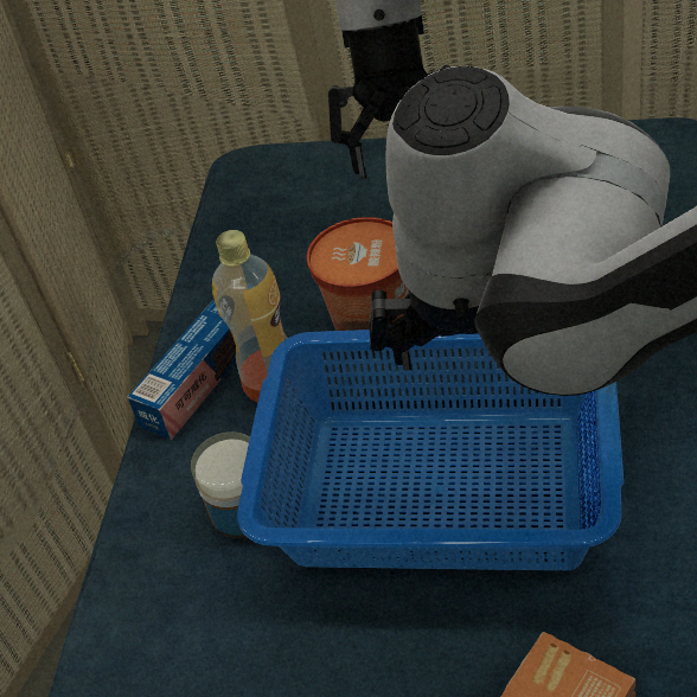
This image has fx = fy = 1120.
The drink bottle at pixel x=254, y=330 is at a depth of 1.21 m.
Pixel x=27, y=612 is at a depth of 1.88 m.
Pixel x=325, y=1 is at a depth of 1.83 m.
Pixel x=289, y=427 is at a depth of 1.17 m.
The blue basket at pixel x=592, y=408 is at a depth of 1.12 m.
